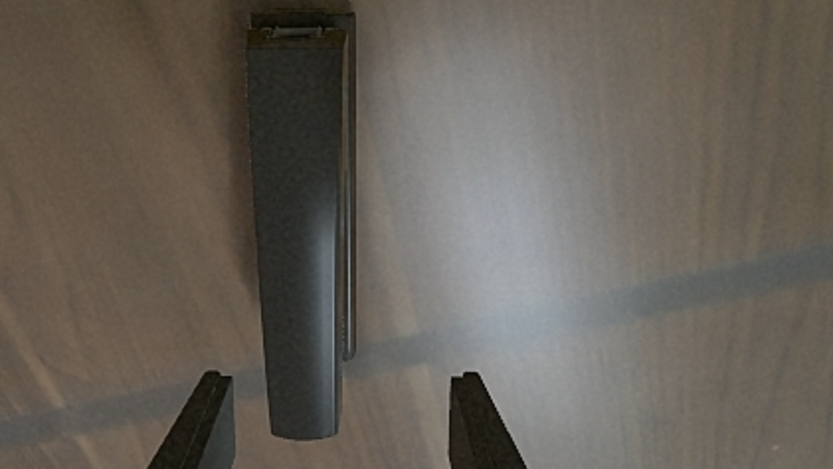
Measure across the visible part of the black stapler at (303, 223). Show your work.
Real size: about 15.6 cm
Edge pixels: (303, 8), (303, 440)
Size in pixels = 440 - 8 = 432 px
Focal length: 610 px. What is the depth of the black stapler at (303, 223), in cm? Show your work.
Depth = focal length * real size / size in pixels = 610 * 15.6 / 432 = 22.0 cm
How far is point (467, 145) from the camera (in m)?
0.242
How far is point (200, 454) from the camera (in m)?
0.123
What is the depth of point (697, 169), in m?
0.247
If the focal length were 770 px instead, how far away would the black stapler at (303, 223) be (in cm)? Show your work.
Depth = focal length * real size / size in pixels = 770 * 15.6 / 432 = 27.8 cm
